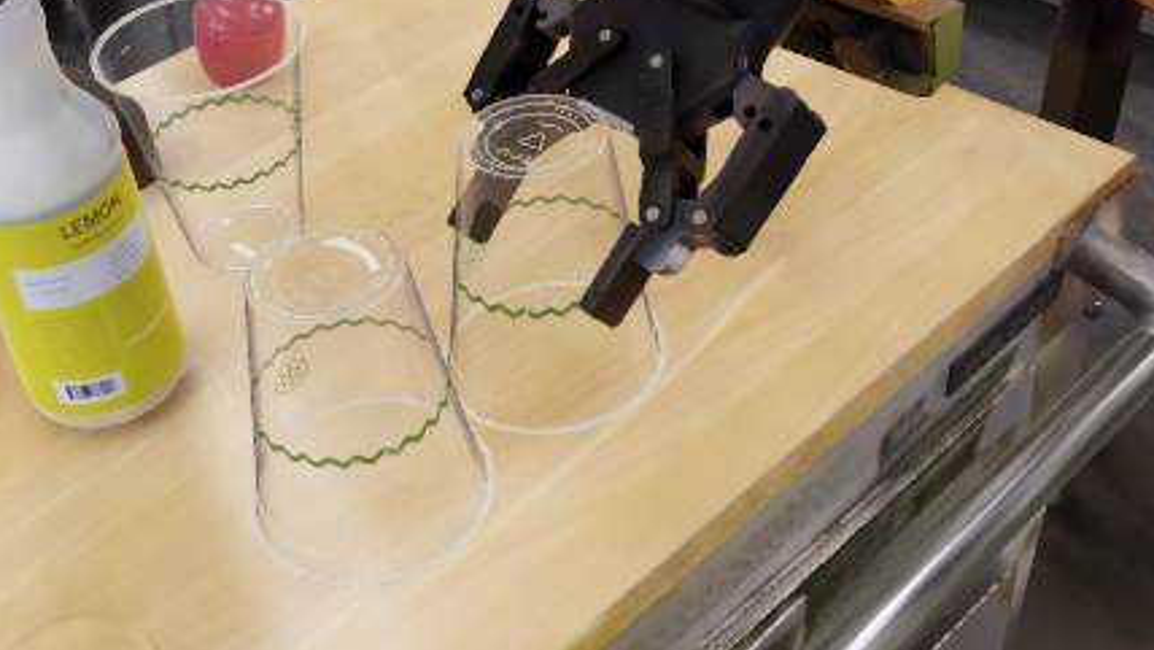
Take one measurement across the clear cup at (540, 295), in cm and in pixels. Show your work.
Real size ≈ 12.8 cm
Endpoints: (489, 105), (576, 429)
Apparent size = √((576 − 489)² + (429 − 105)²) = 335 px
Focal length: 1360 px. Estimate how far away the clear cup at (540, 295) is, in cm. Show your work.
Distance = focal length × real size ÷ apparent size = 1360 × 12.8 ÷ 335 = 52.0 cm
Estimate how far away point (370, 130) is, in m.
0.714
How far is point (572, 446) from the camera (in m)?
0.524
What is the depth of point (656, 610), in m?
0.491
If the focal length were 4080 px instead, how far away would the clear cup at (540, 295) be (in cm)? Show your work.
Distance = focal length × real size ÷ apparent size = 4080 × 12.8 ÷ 335 = 155.9 cm
